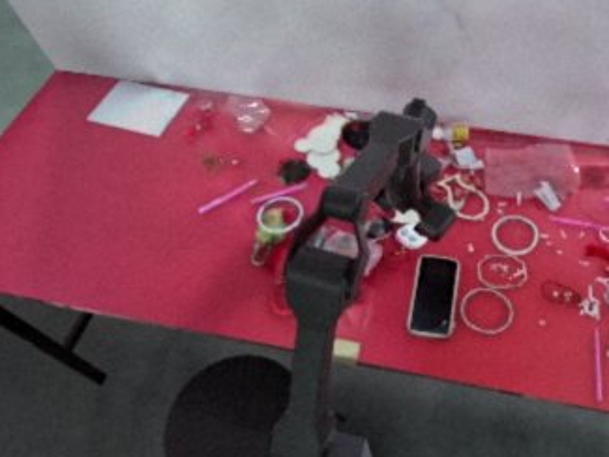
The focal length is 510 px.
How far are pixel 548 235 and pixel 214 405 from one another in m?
0.80

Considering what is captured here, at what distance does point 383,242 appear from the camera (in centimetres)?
99.5

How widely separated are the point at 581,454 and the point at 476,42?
116.4cm

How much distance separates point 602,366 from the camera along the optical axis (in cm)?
77.2

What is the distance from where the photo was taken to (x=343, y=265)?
553mm

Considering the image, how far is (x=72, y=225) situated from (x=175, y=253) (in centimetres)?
23.9

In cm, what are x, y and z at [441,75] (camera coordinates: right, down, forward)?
(29.8, -31.5, 104.3)

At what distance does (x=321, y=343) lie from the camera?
0.59m

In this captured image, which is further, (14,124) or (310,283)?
(14,124)

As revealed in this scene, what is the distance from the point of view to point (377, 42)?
103.8cm

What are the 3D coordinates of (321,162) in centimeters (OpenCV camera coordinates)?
(5.5, -14.2, 113.9)

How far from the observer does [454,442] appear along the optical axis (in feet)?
4.61

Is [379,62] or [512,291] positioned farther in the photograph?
[379,62]

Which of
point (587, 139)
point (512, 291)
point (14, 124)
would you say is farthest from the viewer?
point (14, 124)

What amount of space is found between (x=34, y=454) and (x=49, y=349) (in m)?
0.38

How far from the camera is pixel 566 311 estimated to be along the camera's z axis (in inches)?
32.99

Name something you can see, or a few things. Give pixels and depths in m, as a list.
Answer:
- phone (435, 283): 0.909 m
- white card (133, 113): 1.329 m
- clear plastic bag (546, 162): 1.019 m

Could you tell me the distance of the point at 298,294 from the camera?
57.5cm
